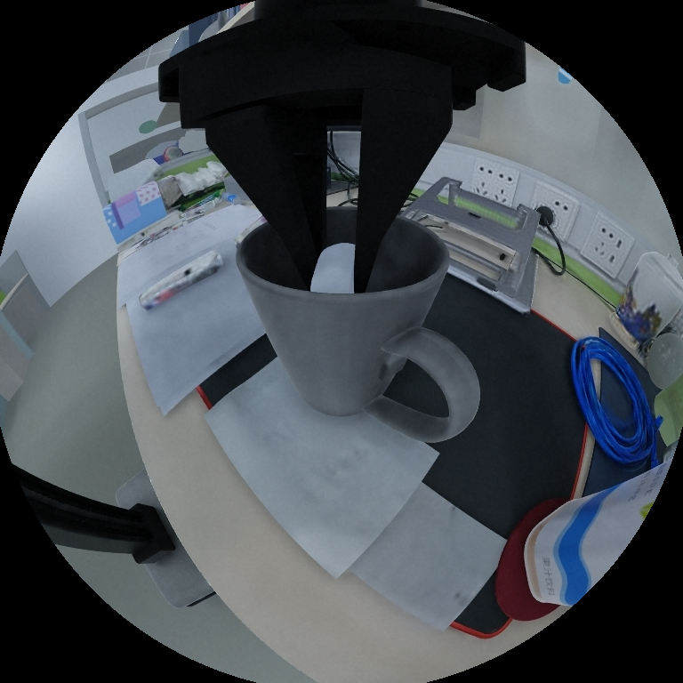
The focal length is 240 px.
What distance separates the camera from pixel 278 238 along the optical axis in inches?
4.39

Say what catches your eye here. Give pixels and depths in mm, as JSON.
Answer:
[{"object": "small white napkin", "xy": [462, 555], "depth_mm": 82}, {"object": "grey metal laptop stand", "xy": [505, 226], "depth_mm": 299}, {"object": "blue cable coil", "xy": [581, 389], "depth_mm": 134}, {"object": "grey mug", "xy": [338, 370], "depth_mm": 91}]

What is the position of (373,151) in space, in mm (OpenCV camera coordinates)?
(7, -44, 44)

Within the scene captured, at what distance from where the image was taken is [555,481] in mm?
99

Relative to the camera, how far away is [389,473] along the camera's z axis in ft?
0.389

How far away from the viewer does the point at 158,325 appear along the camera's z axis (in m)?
0.202

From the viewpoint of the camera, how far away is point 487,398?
147mm

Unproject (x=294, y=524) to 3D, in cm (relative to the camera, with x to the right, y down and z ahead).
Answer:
(-2.4, 9.5, 9.9)

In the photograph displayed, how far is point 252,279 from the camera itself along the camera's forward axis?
0.068 meters

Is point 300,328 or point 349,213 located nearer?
point 300,328

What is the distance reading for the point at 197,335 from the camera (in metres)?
0.189

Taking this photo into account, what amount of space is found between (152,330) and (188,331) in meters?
0.053

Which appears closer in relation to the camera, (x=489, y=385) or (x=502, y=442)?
(x=502, y=442)

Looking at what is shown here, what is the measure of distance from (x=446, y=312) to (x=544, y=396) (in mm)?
115

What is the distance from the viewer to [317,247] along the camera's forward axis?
9.8cm

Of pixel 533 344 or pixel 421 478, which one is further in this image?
pixel 533 344

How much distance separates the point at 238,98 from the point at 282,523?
167 millimetres

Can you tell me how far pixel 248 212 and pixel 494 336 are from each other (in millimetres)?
456
